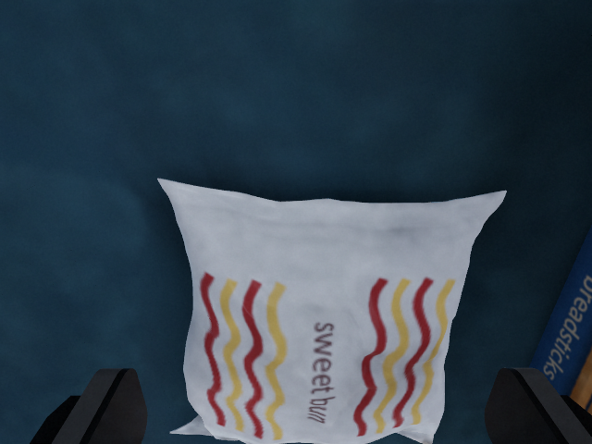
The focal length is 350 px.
How much distance separates the camera from the white snack bag seen at (315, 282) (inches)? Leave out the unit. 3.3
How far would I have to move to get from point (388, 294) to the white snack bag seen at (315, 282) in a straight line (inches)? Leave out the unit. 0.8
So how far away from us is point (285, 289) in this picture (inches)? Leave out the unit. 3.4
the depth at point (367, 441) (inches)? Leave out the unit. 4.4
Depth ordering question: point (312, 424) in front of point (57, 422) relative to the camera? No.
Is distance camera to point (388, 262) smaller than 6 inches? Yes.
does the camera sit more than 8.6 inches from point (335, 215) No.
does the camera sit more than 5.5 inches from point (388, 294) No.
